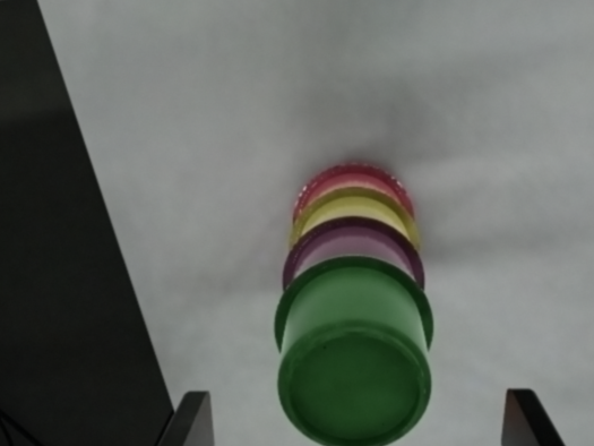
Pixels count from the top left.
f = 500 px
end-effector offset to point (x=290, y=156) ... 36 millimetres to the left / 40 millimetres up / 152 millimetres forward.
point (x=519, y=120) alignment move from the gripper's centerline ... 89 millimetres to the right / 60 millimetres up.
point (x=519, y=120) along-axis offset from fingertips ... 151 millimetres.
